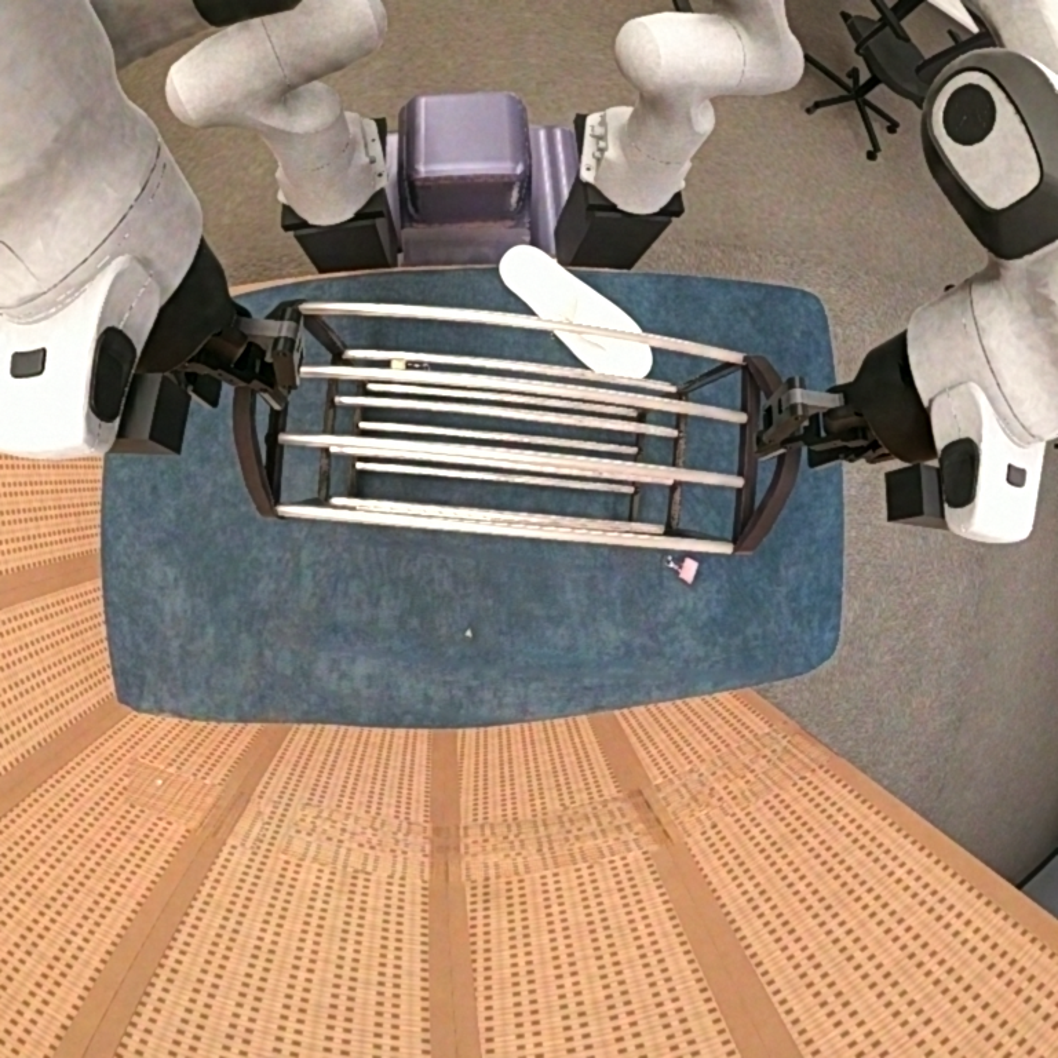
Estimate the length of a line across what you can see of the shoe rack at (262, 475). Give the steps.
Physical size ≈ 17.9 cm
Edge pixels: (509, 535), (525, 315)
Apparent size = sqrt((525 - 509)^2 + (535 - 315)^2) = 221 px
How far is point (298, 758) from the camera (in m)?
1.046
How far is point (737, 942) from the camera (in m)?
0.521
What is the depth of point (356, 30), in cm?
33.4
